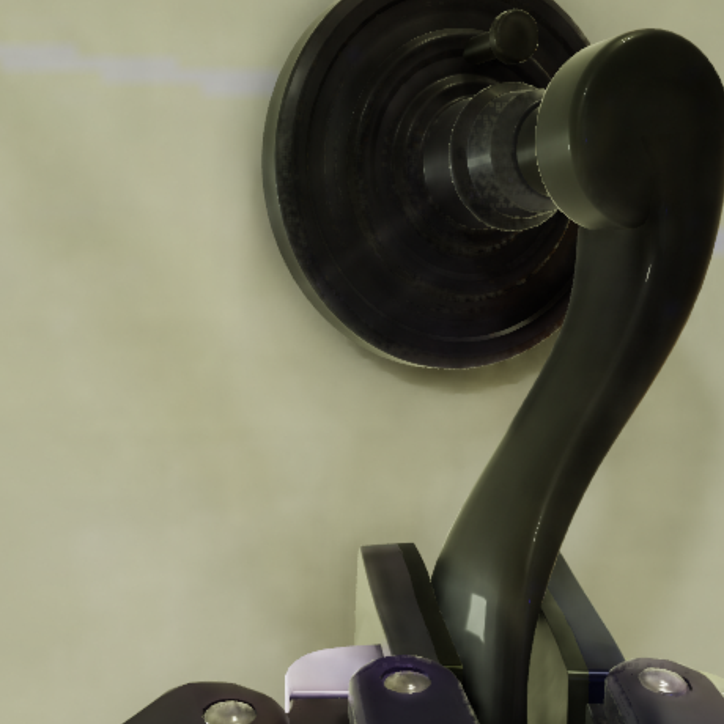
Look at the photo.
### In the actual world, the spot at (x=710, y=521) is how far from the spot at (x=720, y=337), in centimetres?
About 3.5 centimetres.

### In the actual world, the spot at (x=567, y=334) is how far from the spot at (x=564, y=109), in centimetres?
About 2.8 centimetres.

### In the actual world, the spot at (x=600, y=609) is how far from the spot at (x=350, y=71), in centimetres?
About 10.6 centimetres.

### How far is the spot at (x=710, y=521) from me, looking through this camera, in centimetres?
It's roughly 23.5 centimetres from the lens.

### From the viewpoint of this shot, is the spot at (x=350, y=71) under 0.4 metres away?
Yes.

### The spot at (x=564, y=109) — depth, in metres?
Maybe 0.156 metres.

